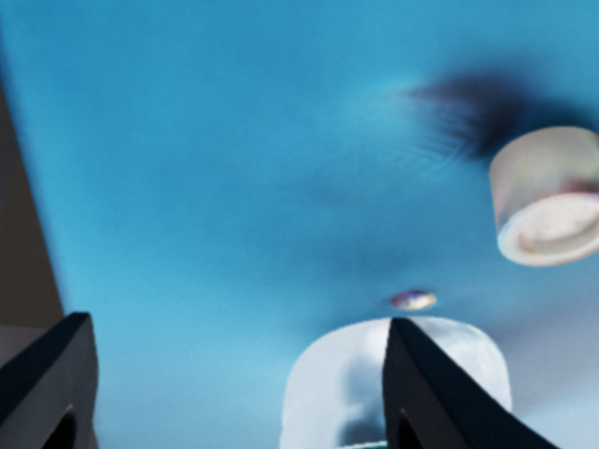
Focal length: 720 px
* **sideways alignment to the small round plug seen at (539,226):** right by 0.054m
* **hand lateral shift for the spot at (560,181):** right by 0.053m
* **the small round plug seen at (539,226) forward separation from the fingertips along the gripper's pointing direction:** 0.021m
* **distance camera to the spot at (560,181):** 0.120m
